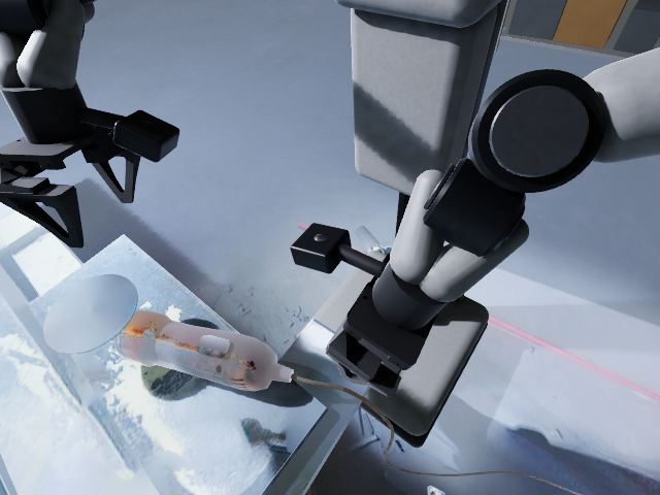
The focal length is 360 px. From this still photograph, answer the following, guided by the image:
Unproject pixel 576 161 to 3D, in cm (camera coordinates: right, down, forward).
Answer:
(13.0, -4.5, 18.9)

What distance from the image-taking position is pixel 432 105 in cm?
47.0

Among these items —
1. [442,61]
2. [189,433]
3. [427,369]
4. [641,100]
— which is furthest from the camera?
[427,369]

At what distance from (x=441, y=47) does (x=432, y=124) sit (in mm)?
98

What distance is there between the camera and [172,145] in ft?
1.131

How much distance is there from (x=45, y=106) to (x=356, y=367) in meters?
0.342

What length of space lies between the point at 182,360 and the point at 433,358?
0.804m

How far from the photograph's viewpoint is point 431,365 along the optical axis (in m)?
1.052

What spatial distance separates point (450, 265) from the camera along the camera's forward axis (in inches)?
10.06

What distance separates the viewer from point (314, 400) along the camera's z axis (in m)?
0.473

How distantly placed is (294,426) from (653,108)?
0.454 m

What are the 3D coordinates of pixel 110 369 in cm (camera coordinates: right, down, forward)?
(-32.0, 17.8, 52.3)

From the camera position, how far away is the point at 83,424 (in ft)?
1.570

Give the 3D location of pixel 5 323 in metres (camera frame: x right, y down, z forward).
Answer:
(-0.534, 0.125, 0.590)

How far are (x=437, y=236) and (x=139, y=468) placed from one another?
456mm

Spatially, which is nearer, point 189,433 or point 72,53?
point 72,53

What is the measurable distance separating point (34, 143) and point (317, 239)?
26.8 cm

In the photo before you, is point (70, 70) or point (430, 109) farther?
point (430, 109)

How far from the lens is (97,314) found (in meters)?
0.473

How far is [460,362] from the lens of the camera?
3.489ft

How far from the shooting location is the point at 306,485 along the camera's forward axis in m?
0.428

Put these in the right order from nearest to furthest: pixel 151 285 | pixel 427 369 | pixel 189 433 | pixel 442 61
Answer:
1. pixel 442 61
2. pixel 189 433
3. pixel 151 285
4. pixel 427 369
